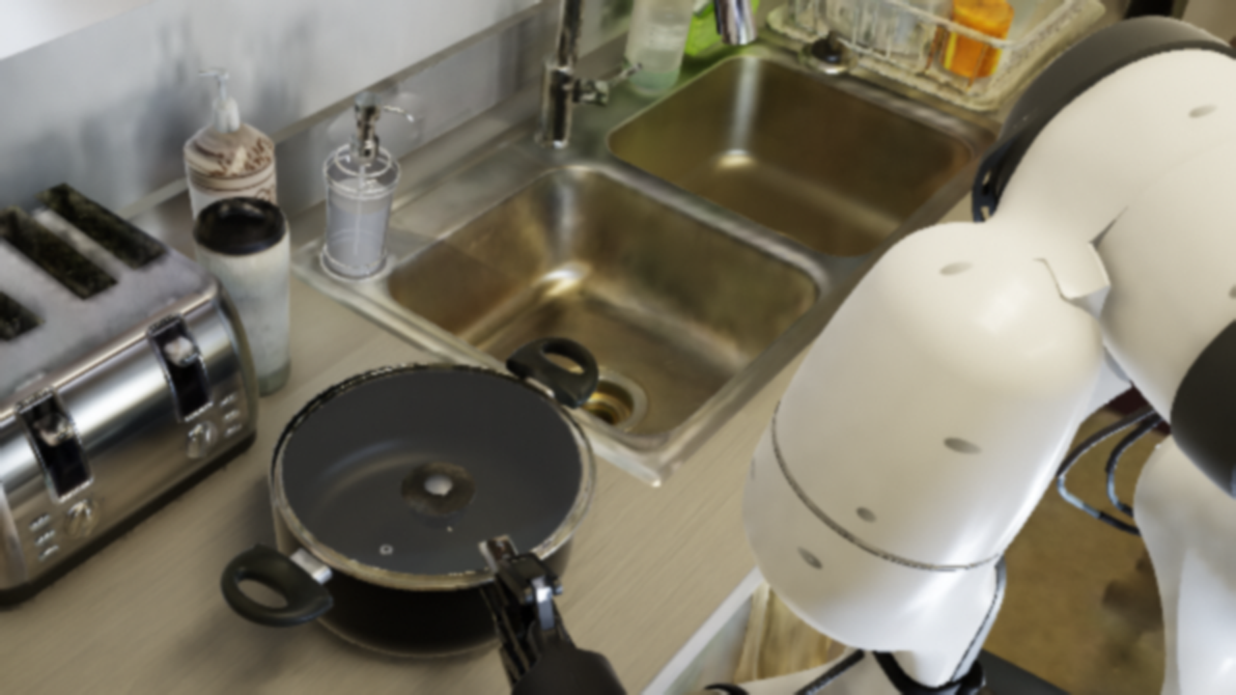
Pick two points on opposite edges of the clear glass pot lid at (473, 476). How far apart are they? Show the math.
Real size: about 25.0 cm
Edge pixels: (274, 476), (596, 476)
Apparent size = 596 - 274 = 322 px
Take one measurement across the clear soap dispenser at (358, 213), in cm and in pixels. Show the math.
Real size: about 6.3 cm
Edge pixels: (326, 212), (390, 214)
Apparent size = sqrt((390 - 326)^2 + (214 - 212)^2) = 64 px
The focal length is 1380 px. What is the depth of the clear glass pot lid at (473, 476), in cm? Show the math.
Distance = focal length * real size / apparent size = 1380 * 25.0 / 322 = 107.1 cm
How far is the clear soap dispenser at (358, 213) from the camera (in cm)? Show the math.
Distance = focal length * real size / apparent size = 1380 * 6.3 / 64 = 135.8 cm
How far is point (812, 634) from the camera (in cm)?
147.6
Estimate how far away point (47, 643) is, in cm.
104.9
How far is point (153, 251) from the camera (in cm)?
115.3
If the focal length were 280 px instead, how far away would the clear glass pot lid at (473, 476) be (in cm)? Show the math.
Distance = focal length * real size / apparent size = 280 * 25.0 / 322 = 21.7 cm
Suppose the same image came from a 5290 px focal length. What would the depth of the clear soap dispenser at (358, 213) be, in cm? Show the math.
Distance = focal length * real size / apparent size = 5290 * 6.3 / 64 = 520.7 cm
